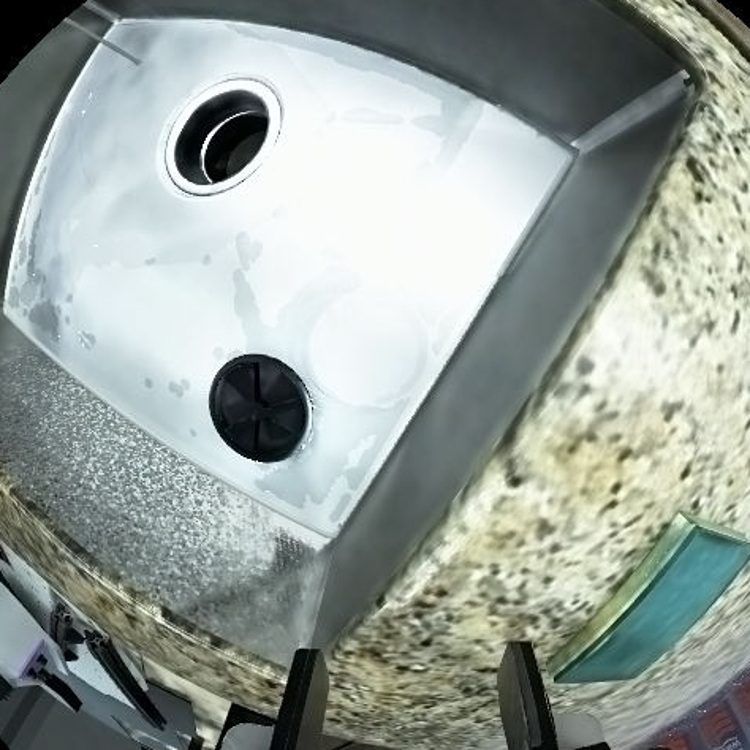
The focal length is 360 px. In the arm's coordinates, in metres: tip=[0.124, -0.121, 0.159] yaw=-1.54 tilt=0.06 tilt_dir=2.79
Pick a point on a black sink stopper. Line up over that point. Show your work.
Black sink stopper: at (271, 429)
Spot straight below the gripper: (414, 529)
Offset right in the picture ≈ -0.114 m
Offset up in the picture ≈ -0.007 m (measured parallel to the ground, though from here the point appears above the landing spot)
Picture right, in the arm's axes = (cos(yaw), sin(yaw)) = (cos(-1.54), sin(-1.54)) = (0.031, -1.000)
Picture up, in the arm's axes = (-sin(yaw), cos(yaw)) = (1.000, 0.031)
Move = offset right · picture right + offset up · picture up = -0.114 · (0.031, -1.000) + (-0.007) · (1.000, 0.031) = (-0.011, 0.114) m
Target = tip + move = (0.124, -0.121) + (-0.011, 0.114) = (0.113, -0.007) m
Length of the move = √((-0.011)² + 0.114²) = 0.115 m
Lined up already (within 0.02 m)? 0.115 ≥ 0.02, so no
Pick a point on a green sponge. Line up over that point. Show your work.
Green sponge: at (660, 584)
Spot straight below the gripper: (414, 529)
Offset right in the picture ≈ 0.109 m
Offset up in the picture ≈ -0.010 m
Picture right, in the arm's axes = (cos(yaw), sin(yaw)) = (cos(-1.54), sin(-1.54)) = (0.031, -1.000)
Picture up, in the arm's axes = (-sin(yaw), cos(yaw)) = (1.000, 0.031)
Move = offset right · picture right + offset up · picture up = 0.109 · (0.031, -1.000) + (-0.010) · (1.000, 0.031) = (-0.007, -0.109) m
Target = tip + move = (0.124, -0.121) + (-0.007, -0.109) = (0.117, -0.230) m
Length of the move = √((-0.007)² + (-0.109)²) = 0.109 m
Lined up already (within 0.02 m)? 0.109 ≥ 0.02, so no
